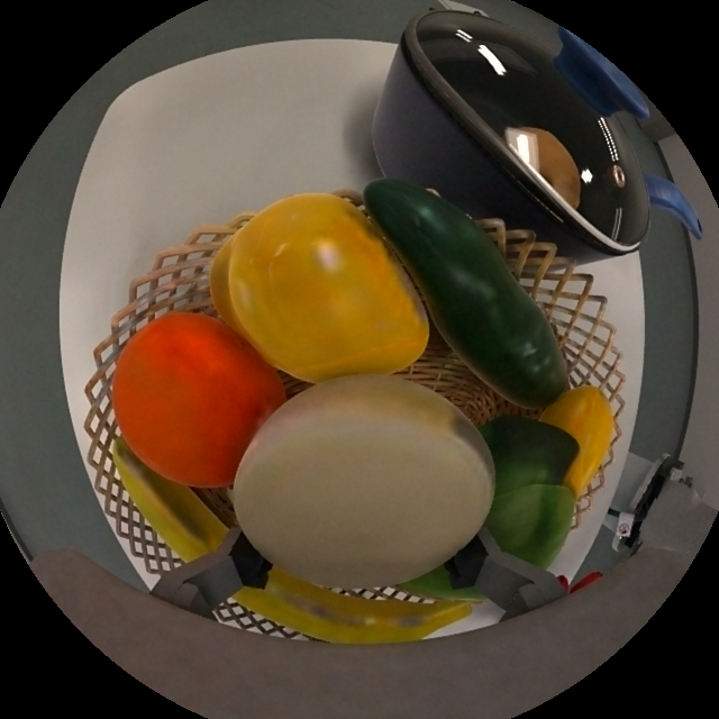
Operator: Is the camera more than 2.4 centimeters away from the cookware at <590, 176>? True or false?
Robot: true
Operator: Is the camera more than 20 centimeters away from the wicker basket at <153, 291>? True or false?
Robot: false
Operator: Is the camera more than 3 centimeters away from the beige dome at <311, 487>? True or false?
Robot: true
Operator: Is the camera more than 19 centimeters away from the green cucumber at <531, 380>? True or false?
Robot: false
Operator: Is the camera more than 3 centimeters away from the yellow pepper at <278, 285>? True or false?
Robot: true
